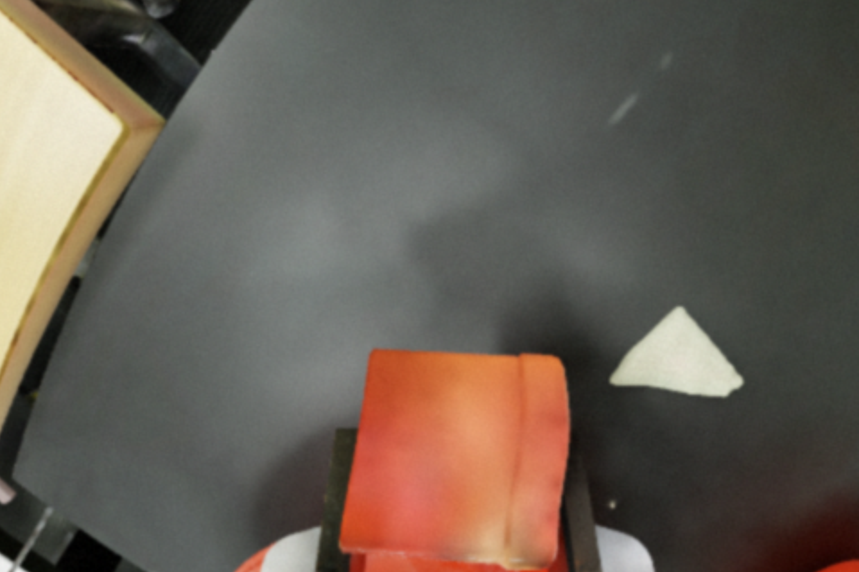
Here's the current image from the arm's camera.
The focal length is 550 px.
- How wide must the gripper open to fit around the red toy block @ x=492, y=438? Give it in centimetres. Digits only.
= 4.2
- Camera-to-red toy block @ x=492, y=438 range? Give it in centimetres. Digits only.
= 11.0
